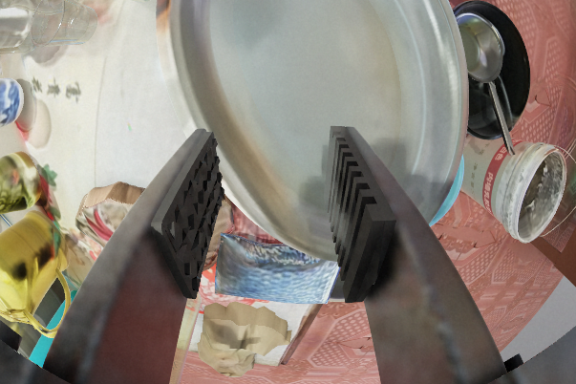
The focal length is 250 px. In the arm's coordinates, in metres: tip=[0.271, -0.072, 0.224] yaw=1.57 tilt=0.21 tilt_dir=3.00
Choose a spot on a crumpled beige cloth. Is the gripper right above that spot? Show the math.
Crumpled beige cloth: pixel (226, 337)
Spot straight below the gripper: (274, 114)
Gap right in the image ≈ -0.071 m
Gap up in the image ≈ -0.268 m
Image right, in the arm's axes = (cos(yaw), sin(yaw)) = (cos(1.57), sin(1.57)) = (0.001, 1.000)
Image up, in the arm's axes = (-sin(yaw), cos(yaw)) = (-1.000, 0.001)
Move = gap right × image right + gap up × image up = -0.071 × (0.001, 1.000) + (-0.268) × (-1.000, 0.001) = (0.268, -0.071) m
Goal = tip + move = (0.271, -0.072) + (0.268, -0.071) = (0.539, -0.143) m
Length of the move = √(0.268² + (-0.071)²) = 0.277 m
Lined up (within 0.02 m)? 0.277 ≥ 0.02, so no
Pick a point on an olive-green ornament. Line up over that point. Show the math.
Olive-green ornament: pixel (22, 188)
Spot straight below the gripper: (274, 114)
Gap right in the image ≈ -0.298 m
Gap up in the image ≈ -0.043 m
Image right, in the arm's axes = (cos(yaw), sin(yaw)) = (cos(1.57), sin(1.57)) = (0.001, 1.000)
Image up, in the arm's axes = (-sin(yaw), cos(yaw)) = (-1.000, 0.001)
Move = gap right × image right + gap up × image up = -0.298 × (0.001, 1.000) + (-0.043) × (-1.000, 0.001) = (0.043, -0.298) m
Goal = tip + move = (0.271, -0.072) + (0.043, -0.298) = (0.314, -0.370) m
Length of the move = √(0.043² + (-0.298)²) = 0.301 m
Lined up before moving (within 0.02 m)? 0.301 ≥ 0.02, so no
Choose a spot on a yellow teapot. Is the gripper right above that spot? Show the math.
Yellow teapot: pixel (14, 261)
Spot straight below the gripper: (274, 114)
Gap right in the image ≈ -0.299 m
Gap up in the image ≈ -0.109 m
Image right, in the arm's axes = (cos(yaw), sin(yaw)) = (cos(1.57), sin(1.57)) = (0.001, 1.000)
Image up, in the arm's axes = (-sin(yaw), cos(yaw)) = (-1.000, 0.001)
Move = gap right × image right + gap up × image up = -0.299 × (0.001, 1.000) + (-0.109) × (-1.000, 0.001) = (0.109, -0.299) m
Goal = tip + move = (0.271, -0.072) + (0.109, -0.299) = (0.380, -0.371) m
Length of the move = √(0.109² + (-0.299)²) = 0.318 m
Lined up (within 0.02 m)? 0.318 ≥ 0.02, so no
